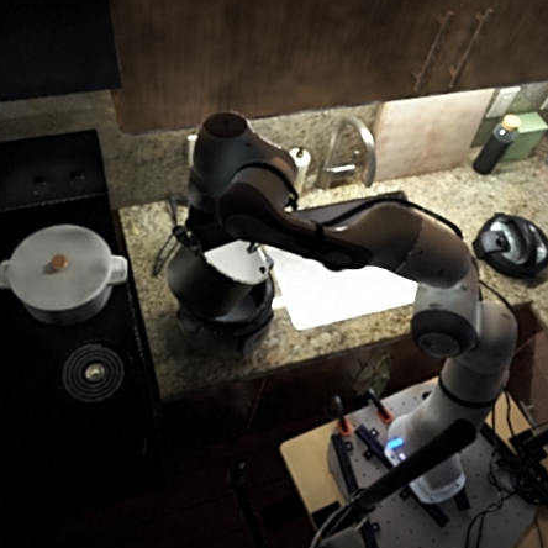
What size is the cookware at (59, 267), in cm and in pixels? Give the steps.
Actual span: about 24.4 cm
Opposite edges: (13, 291), (107, 244)
Span in pixels = sqrt((107 - 13)^2 + (291 - 244)^2) = 105 px
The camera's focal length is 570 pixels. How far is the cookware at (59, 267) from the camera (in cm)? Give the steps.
Distance from the camera = focal length * actual span / span in pixels = 570 * 24.4 / 105 = 132.5 cm
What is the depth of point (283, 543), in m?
2.041
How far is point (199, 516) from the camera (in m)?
2.060
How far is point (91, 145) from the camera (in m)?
1.390
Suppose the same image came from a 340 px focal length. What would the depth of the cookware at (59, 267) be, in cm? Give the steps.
Distance from the camera = focal length * actual span / span in pixels = 340 * 24.4 / 105 = 79.0 cm
